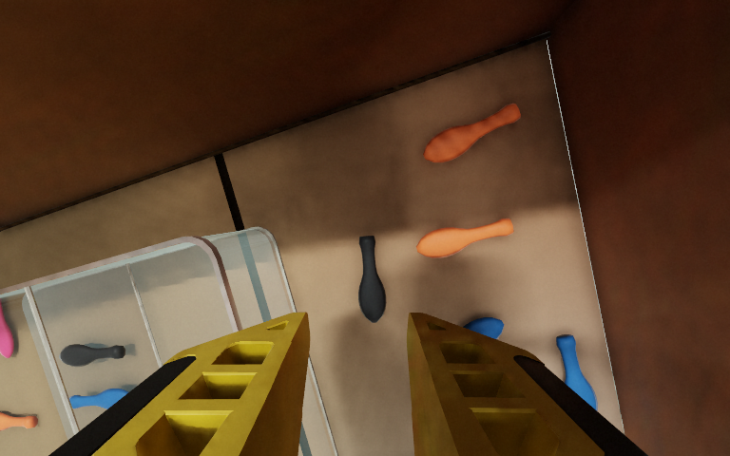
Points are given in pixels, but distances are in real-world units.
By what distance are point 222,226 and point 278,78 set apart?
9.7 centimetres

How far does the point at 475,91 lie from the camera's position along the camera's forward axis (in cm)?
14.2

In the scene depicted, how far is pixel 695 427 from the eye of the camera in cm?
10.4

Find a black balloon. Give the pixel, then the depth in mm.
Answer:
(367, 293), 155 mm

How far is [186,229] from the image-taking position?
0.17m

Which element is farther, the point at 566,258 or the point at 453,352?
the point at 566,258

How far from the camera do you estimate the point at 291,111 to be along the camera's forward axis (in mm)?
142

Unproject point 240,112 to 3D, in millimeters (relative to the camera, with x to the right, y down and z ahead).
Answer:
(-56, -52, 129)

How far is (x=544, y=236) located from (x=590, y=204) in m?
0.02

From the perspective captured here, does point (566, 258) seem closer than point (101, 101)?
No

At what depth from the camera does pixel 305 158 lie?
0.520ft

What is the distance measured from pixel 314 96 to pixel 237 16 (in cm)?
5.8

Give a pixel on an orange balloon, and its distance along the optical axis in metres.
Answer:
[447,142], 0.142 metres

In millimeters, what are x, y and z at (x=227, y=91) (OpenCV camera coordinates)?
(-53, -52, 110)

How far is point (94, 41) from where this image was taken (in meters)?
0.07

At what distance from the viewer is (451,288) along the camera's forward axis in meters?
0.15

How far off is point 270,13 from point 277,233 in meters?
0.11

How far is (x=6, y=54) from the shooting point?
0.07 metres

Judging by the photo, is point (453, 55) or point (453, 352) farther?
point (453, 55)
